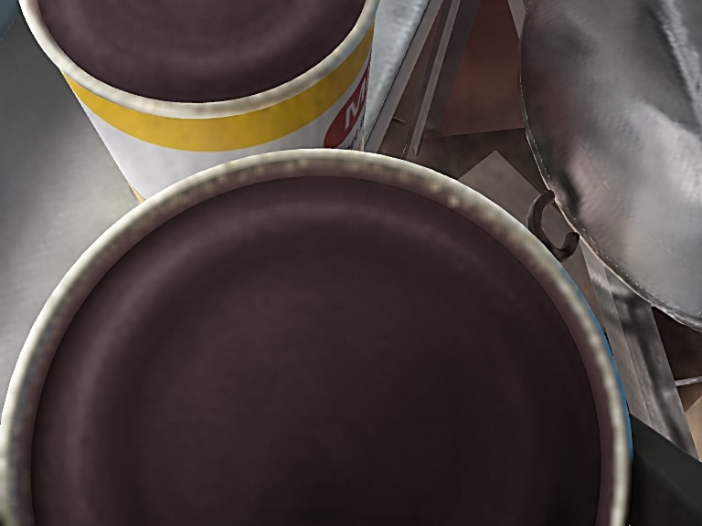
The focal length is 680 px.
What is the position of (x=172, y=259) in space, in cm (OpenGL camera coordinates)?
(-2.4, 0.0, -9.0)

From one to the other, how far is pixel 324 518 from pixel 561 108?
0.369 metres

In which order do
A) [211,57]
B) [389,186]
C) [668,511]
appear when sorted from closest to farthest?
[668,511] → [389,186] → [211,57]

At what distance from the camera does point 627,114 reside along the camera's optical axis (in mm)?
381

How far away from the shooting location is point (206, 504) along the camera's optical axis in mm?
80

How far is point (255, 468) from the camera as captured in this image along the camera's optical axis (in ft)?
0.265

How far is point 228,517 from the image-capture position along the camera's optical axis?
0.259 feet

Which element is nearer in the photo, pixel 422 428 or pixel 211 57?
pixel 422 428

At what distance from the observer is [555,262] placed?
0.295 ft

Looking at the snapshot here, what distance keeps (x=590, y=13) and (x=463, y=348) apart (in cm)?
38.0

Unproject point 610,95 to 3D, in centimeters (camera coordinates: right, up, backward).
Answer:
(14.7, 9.5, -38.7)

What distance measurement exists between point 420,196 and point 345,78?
0.189 feet

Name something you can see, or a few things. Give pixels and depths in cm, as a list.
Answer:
- steel pot (568, 253): 38.6 cm

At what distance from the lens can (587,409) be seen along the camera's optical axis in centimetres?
8.6

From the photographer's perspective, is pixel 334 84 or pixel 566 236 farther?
pixel 566 236

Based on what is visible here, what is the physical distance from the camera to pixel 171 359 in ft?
0.282

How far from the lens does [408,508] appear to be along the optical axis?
0.262 ft
